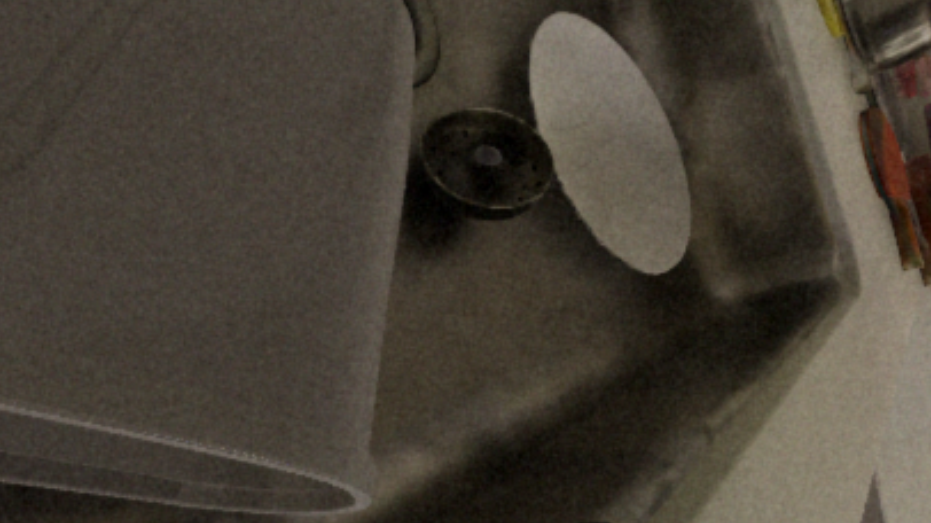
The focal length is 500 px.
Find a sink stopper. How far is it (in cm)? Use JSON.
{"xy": [489, 189], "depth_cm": 30.8}
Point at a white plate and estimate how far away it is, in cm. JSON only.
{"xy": [599, 125], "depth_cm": 45.9}
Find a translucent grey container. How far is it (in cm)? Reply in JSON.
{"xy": [90, 196], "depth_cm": 9.8}
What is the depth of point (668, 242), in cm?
46.9
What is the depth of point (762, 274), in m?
0.524
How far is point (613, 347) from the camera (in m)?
0.385
